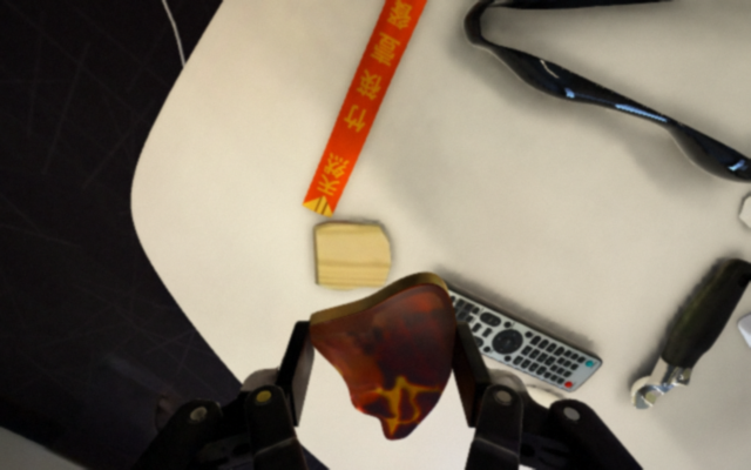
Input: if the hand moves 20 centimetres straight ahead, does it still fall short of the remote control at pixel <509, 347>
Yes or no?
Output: no
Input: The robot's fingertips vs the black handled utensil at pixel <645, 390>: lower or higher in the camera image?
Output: higher
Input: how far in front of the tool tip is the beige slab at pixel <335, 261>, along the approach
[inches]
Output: 5.4 inches
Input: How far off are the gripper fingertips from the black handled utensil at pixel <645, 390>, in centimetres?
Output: 38.5 centimetres
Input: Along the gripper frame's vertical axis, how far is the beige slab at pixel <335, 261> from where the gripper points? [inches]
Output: down: 1.3 inches
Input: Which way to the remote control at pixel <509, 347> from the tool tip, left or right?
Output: right
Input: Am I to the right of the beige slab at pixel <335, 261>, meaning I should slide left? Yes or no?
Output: yes
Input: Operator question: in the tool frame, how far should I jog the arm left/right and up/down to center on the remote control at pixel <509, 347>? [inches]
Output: right: 5.0 inches / down: 4.7 inches
